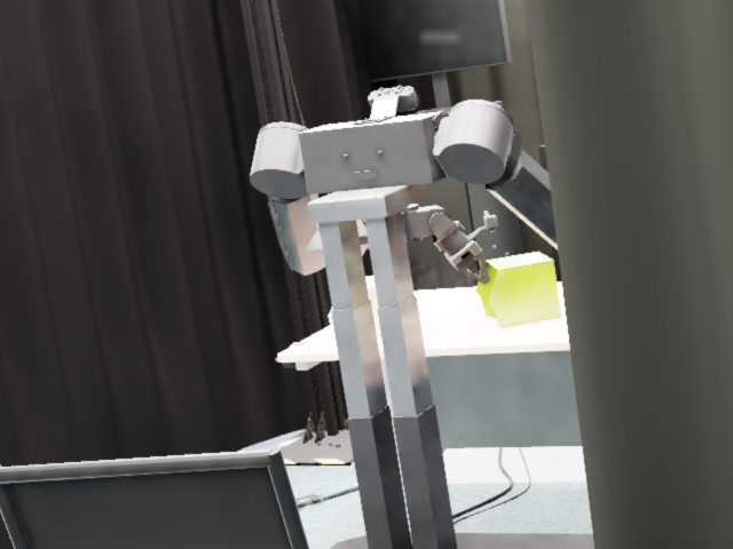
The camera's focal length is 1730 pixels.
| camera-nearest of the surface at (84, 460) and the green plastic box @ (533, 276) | green plastic box @ (533, 276) |
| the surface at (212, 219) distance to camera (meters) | 5.4 |
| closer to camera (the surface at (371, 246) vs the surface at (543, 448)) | surface at (371, 246) |
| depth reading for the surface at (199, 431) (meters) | 5.1 |
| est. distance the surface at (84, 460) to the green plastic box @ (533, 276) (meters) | 1.7 |
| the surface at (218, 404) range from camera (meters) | 5.3 |
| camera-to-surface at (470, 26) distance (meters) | 5.6 |
